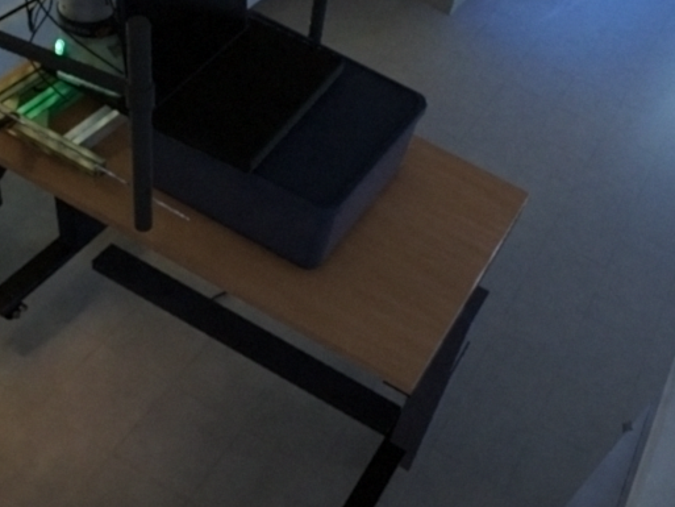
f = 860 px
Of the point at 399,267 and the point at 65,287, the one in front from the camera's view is the point at 399,267.
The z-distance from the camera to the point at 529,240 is 2.9 m.
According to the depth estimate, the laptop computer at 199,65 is 1.7 m from the camera.
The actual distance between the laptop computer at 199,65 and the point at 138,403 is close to 1.1 m.
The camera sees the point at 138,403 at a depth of 2.4 m.
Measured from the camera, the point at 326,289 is 1.7 m away.
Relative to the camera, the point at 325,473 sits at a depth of 2.4 m.
